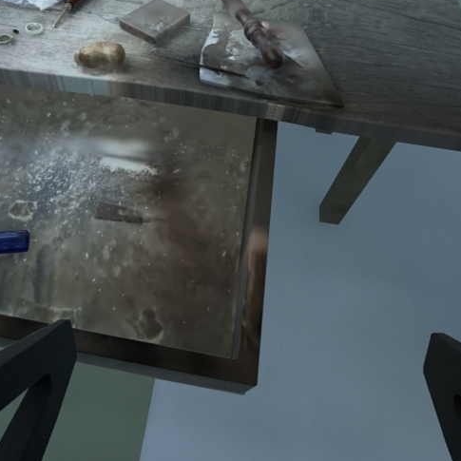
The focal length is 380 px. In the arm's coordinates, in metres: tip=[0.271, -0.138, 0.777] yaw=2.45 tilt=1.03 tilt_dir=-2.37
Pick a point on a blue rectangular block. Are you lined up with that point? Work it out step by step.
Blue rectangular block: pixel (10, 242)
Going straight down, the gripper lands at: (179, 446)
Error right in the image ≈ -0.212 m
Error up in the image ≈ 0.159 m
Image right, in the arm's axes = (cos(yaw), sin(yaw)) = (cos(2.45), sin(2.45)) = (-0.770, 0.638)
Image up, in the arm's axes = (-sin(yaw), cos(yaw)) = (-0.638, -0.770)
Move = error right × image right + error up × image up = -0.212 × (-0.770, 0.638) + 0.159 × (-0.638, -0.770) = (0.062, -0.258) m
Goal = tip + move = (0.271, -0.138) + (0.062, -0.258) = (0.333, -0.396) m
Length of the move = √(0.062² + (-0.258)²) = 0.265 m
Lined up (within 0.02 m)? 0.265 ≥ 0.02, so no
